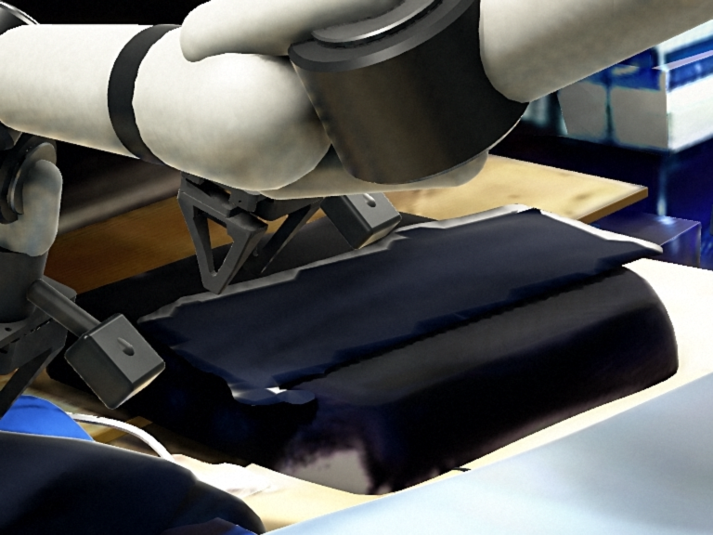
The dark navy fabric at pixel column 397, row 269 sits 1.66 meters from the camera.
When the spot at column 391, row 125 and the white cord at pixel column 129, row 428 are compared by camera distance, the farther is the white cord at pixel column 129, row 428.
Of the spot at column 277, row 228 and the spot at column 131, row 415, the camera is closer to the spot at column 131, row 415.
